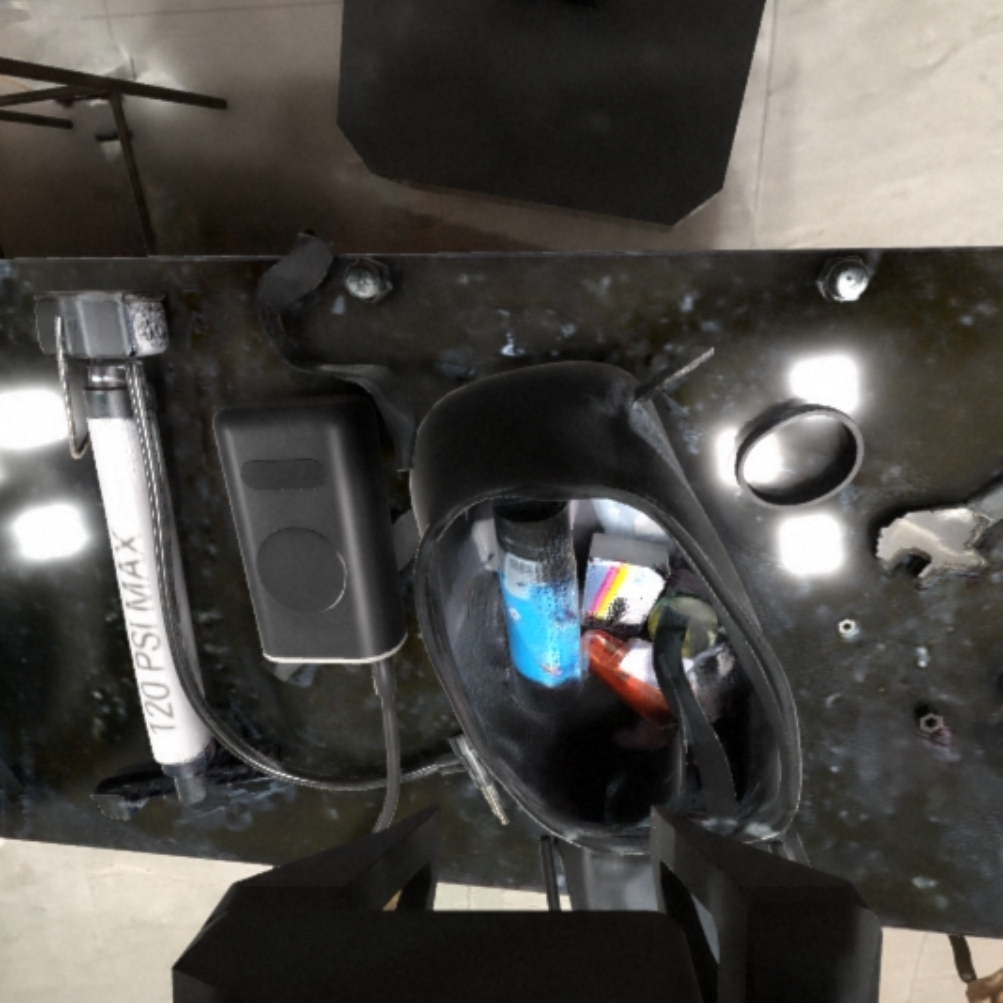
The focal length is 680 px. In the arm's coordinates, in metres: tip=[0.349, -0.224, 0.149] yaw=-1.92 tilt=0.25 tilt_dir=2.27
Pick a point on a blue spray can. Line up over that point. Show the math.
Blue spray can: pixel (524, 543)
Going straight down, the gripper lands at: (588, 578)
Gap right in the image ~ -0.024 m
Gap up in the image ~ 0.033 m
Image right, in the arm's axes = (cos(yaw), sin(yaw)) = (cos(-1.92), sin(-1.92)) = (-0.342, -0.940)
Image up, in the arm's axes = (-sin(yaw), cos(yaw)) = (0.940, -0.342)
Move = gap right * image right + gap up * image up = -0.024 * (-0.342, -0.940) + 0.033 * (0.940, -0.342) = (0.039, 0.011) m
Target = tip + move = (0.349, -0.224) + (0.039, 0.011) = (0.388, -0.213) m
Length of the move = sqrt(0.039**2 + 0.011**2) = 0.041 m
Lined up to begin with (within 0.02 m)? 0.041 >= 0.02, so no
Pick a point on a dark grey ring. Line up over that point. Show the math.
Dark grey ring: pixel (812, 494)
Going straight down, the gripper lands at: (588, 578)
Gap right in the image ~ 0.107 m
Gap up in the image ~ 0.034 m
Image right, in the arm's axes = (cos(yaw), sin(yaw)) = (cos(-1.92), sin(-1.92)) = (-0.342, -0.940)
Image up, in the arm's axes = (-sin(yaw), cos(yaw)) = (0.940, -0.342)
Move = gap right * image right + gap up * image up = 0.107 * (-0.342, -0.940) + 0.034 * (0.940, -0.342) = (-0.005, -0.112) m
Target = tip + move = (0.349, -0.224) + (-0.005, -0.112) = (0.344, -0.336) m
Length of the move = sqrt((-0.005)**2 + (-0.112)**2) = 0.112 m
Lined up to begin with (within 0.02 m)? 0.112 >= 0.02, so no
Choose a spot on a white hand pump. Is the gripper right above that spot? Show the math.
White hand pump: pixel (89, 320)
Going straight down, the gripper lands at: (588, 578)
Gap right in the image ~ -0.240 m
Gap up in the image ~ 0.116 m
Image right, in the arm's axes = (cos(yaw), sin(yaw)) = (cos(-1.92), sin(-1.92)) = (-0.342, -0.940)
Image up, in the arm's axes = (-sin(yaw), cos(yaw)) = (0.940, -0.342)
Move = gap right * image right + gap up * image up = -0.240 * (-0.342, -0.940) + 0.116 * (0.940, -0.342) = (0.191, 0.186) m
Target = tip + move = (0.349, -0.224) + (0.191, 0.186) = (0.540, -0.038) m
Length of the move = sqrt(0.191**2 + 0.186**2) = 0.267 m
Lined up (within 0.02 m)? 0.267 >= 0.02, so no
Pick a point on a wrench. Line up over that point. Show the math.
Wrench: pixel (934, 538)
Going straight down, the gripper lands at: (588, 578)
Gap right in the image ~ 0.166 m
Gap up in the image ~ 0.014 m
Image right, in the arm's axes = (cos(yaw), sin(yaw)) = (cos(-1.92), sin(-1.92)) = (-0.342, -0.940)
Image up, in the arm's axes = (-sin(yaw), cos(yaw)) = (0.940, -0.342)
Move = gap right * image right + gap up * image up = 0.166 * (-0.342, -0.940) + 0.014 * (0.940, -0.342) = (-0.044, -0.161) m
Target = tip + move = (0.349, -0.224) + (-0.044, -0.161) = (0.305, -0.385) m
Length of the move = sqrt((-0.044)**2 + (-0.161)**2) = 0.167 m
Lined up to begin with (within 0.02 m)? 0.167 >= 0.02, so no
